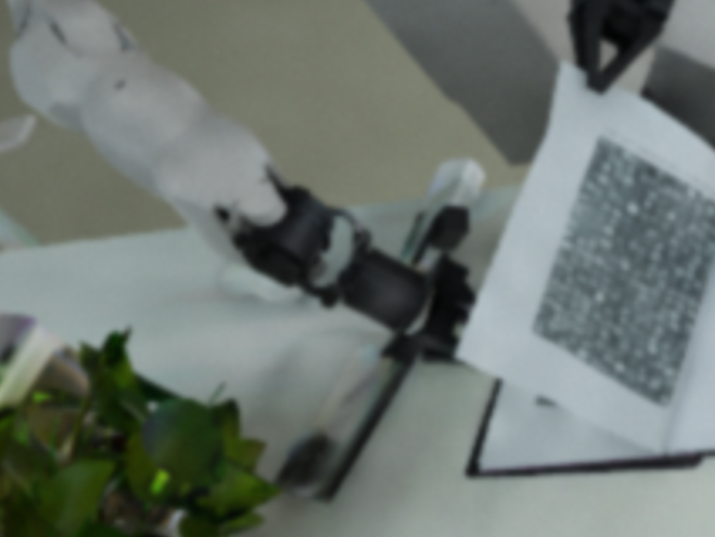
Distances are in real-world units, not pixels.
How much distance lies between the spot at 689,160 and the spot at 112,309, point to point? 0.8 m
distance camera the spot at 217,265 It's 1.8 m away.
Any idea how far the spot at 210,130 is from the spot at 652,204? ~0.4 m
Estimate how far from the lens the spot at 251,383 is. Close to 1.7 m.
